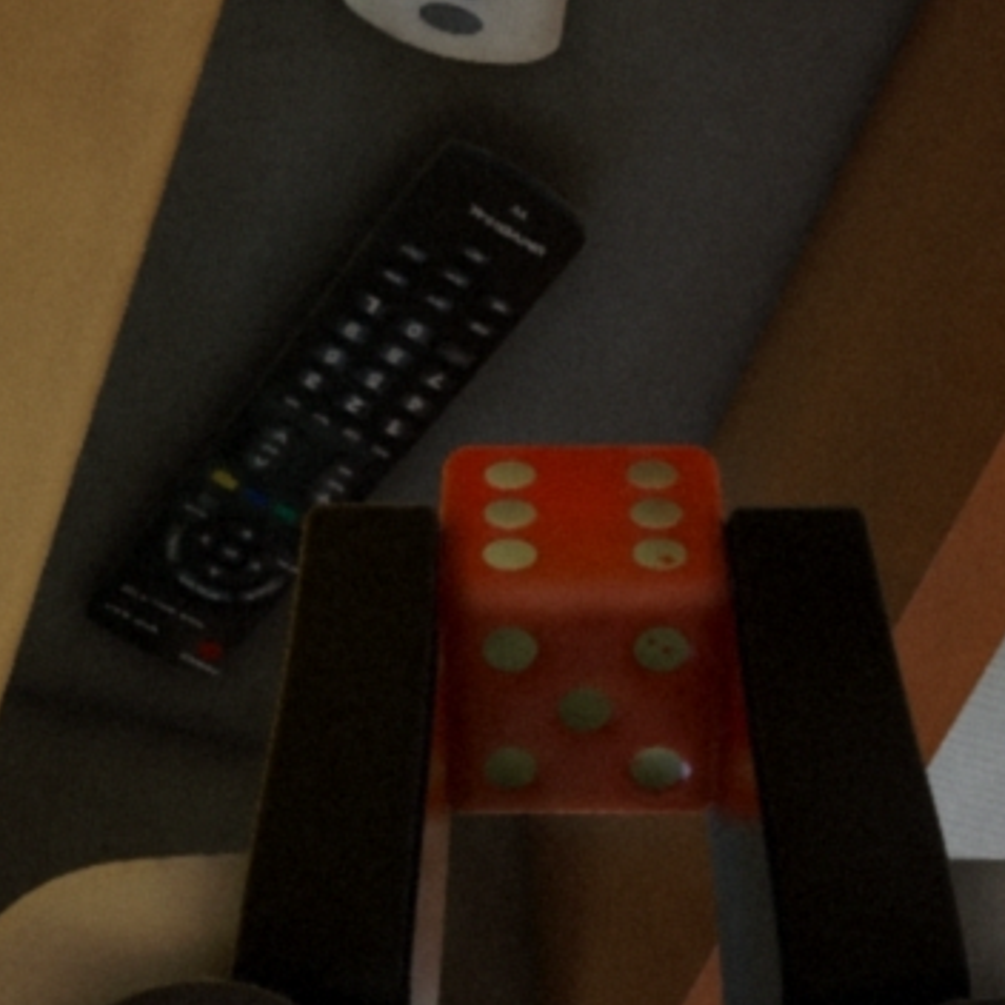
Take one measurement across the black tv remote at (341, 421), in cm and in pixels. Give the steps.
Actual span ≈ 4.8 cm
Opposite edges: (271, 362), (394, 465)
Span in pixels = √((394 − 271)² + (465 − 362)²) = 160 px
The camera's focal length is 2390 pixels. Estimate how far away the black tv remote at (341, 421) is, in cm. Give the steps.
Distance from the camera = focal length × actual span / span in pixels = 2390 × 4.8 / 160 = 71.7 cm
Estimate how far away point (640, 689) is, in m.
0.123
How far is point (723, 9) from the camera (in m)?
0.663
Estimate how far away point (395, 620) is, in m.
0.116
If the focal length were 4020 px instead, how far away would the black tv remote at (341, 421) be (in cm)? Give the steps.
Distance from the camera = focal length × actual span / span in pixels = 4020 × 4.8 / 160 = 120.6 cm
